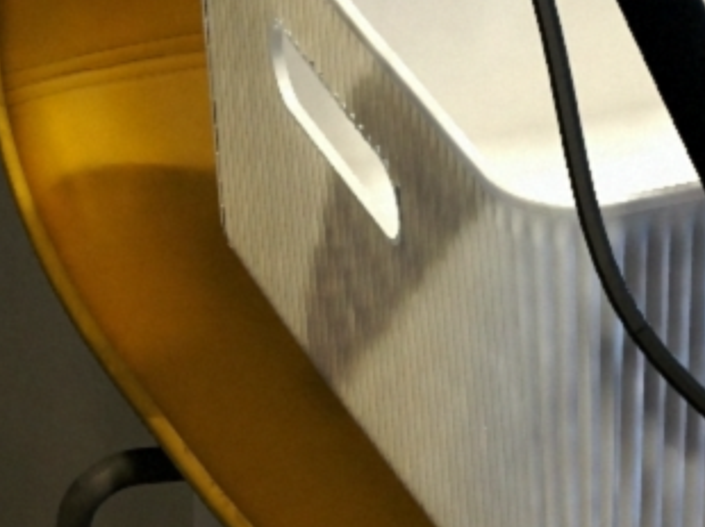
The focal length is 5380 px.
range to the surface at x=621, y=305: 1.1 m
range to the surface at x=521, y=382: 1.4 m
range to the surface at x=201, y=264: 1.7 m
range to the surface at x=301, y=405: 1.6 m
